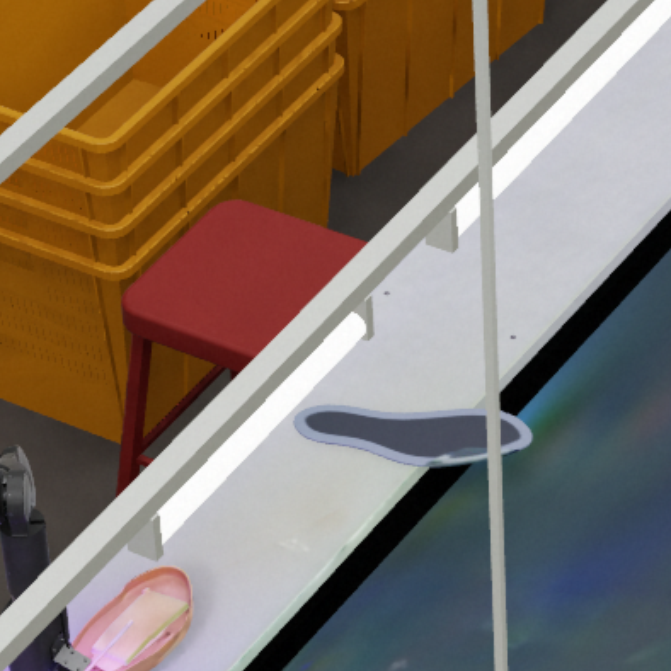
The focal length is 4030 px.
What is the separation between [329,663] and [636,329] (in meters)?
0.694

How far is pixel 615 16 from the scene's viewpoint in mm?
3669

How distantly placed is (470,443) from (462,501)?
69 millimetres

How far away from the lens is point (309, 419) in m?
4.800

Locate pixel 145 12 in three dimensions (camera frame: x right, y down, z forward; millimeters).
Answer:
(-171, -290, 3622)

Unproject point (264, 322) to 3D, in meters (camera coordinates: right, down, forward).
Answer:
(-0.095, -0.017, 5.417)

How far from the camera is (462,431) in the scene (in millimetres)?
4769

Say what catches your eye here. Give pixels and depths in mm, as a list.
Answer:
- dark insole (443, 430): 4773 mm

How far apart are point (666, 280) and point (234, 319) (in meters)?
0.664

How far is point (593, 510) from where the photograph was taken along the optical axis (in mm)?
4727

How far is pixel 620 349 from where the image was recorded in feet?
16.265

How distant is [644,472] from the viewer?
187.99 inches

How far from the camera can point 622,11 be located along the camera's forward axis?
3.675 meters

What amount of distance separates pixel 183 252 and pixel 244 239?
8.8 centimetres

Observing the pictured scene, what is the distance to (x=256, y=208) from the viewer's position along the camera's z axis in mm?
5619
